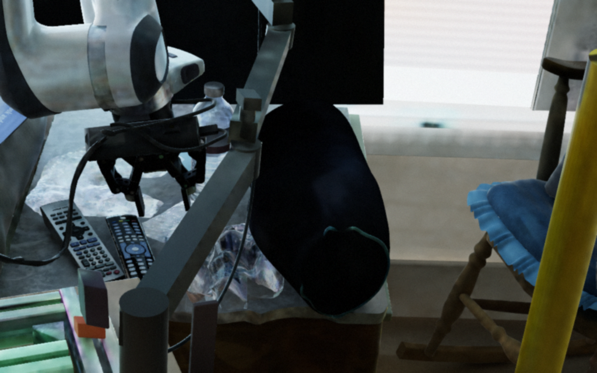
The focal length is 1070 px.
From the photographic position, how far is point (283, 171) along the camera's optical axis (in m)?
1.470

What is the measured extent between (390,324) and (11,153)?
3.494ft

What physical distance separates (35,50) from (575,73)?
1128 millimetres

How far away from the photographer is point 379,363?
88.76 inches

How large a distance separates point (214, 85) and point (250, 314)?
358mm

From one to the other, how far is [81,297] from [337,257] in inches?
19.81

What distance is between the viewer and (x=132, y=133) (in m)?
1.248

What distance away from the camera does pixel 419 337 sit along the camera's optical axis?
92.24 inches

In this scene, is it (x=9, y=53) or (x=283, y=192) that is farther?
(x=283, y=192)

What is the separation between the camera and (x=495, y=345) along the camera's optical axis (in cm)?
234.0

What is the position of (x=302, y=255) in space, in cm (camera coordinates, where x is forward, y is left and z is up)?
(137.9, -0.5, -8.9)

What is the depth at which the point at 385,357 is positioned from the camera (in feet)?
7.456

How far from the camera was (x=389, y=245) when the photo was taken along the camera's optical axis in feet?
4.649

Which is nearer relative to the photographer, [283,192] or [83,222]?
[283,192]

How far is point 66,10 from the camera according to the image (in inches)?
63.29

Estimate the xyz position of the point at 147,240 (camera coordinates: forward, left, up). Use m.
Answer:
(1.570, 0.222, -0.079)

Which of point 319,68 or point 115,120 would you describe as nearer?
point 115,120

